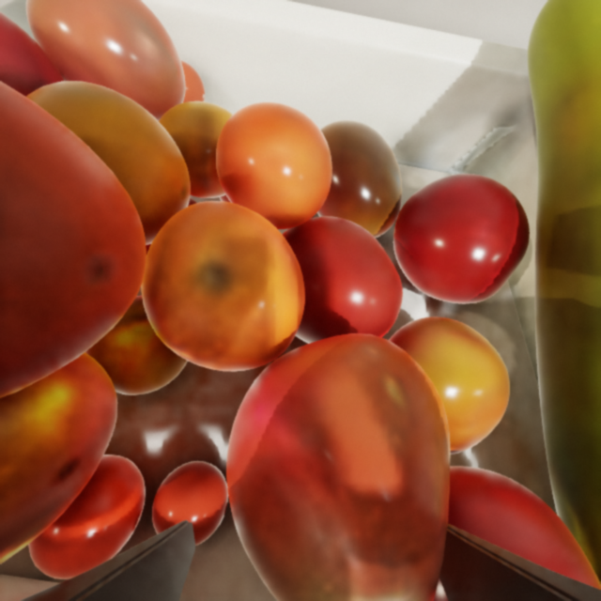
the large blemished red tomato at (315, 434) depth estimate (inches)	2
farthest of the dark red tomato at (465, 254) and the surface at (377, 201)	surface at (377, 201)
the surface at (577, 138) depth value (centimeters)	14
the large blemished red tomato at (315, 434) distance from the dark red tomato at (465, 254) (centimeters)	14
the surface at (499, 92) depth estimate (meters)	0.24
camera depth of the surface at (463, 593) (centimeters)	7
